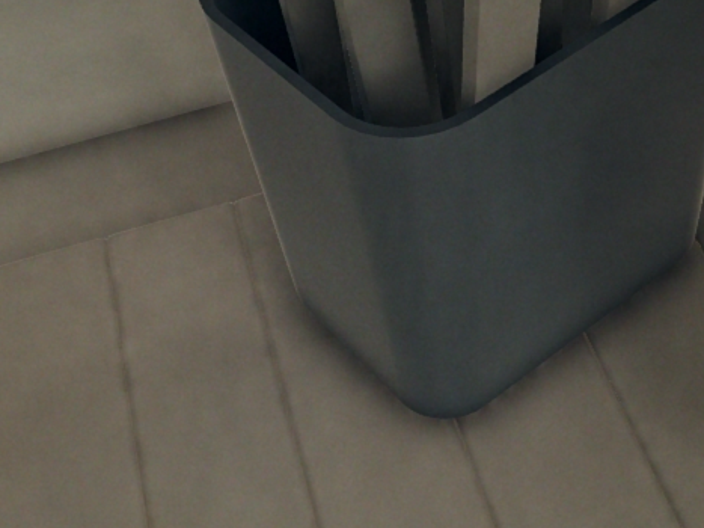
Q1. distance from camera to the dark blue container at (570, 219)?
A1. 18.8 cm.

Q2. I want to know how far the flat stick at (507, 39) is from the camera.
A2. About 15.1 cm.

Q3. Give the depth of the surface at (582, 469) relative to the camera.
A3. It's 20.1 cm away.

